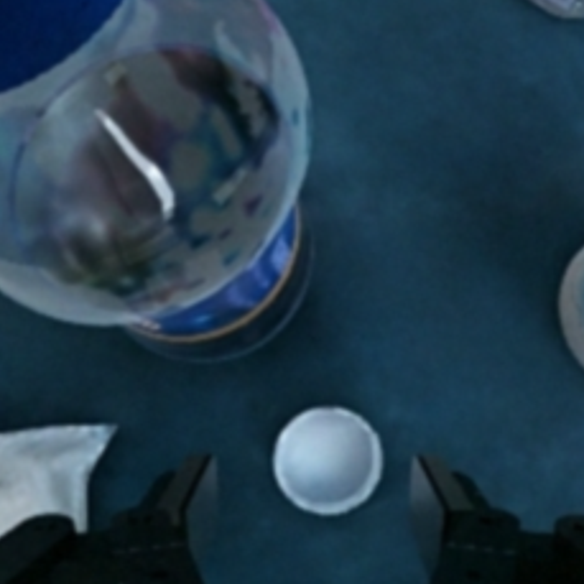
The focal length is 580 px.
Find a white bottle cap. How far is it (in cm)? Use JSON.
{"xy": [309, 447], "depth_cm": 17.8}
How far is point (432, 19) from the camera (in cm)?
19.3
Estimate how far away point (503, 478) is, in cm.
17.8
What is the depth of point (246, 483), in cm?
17.9
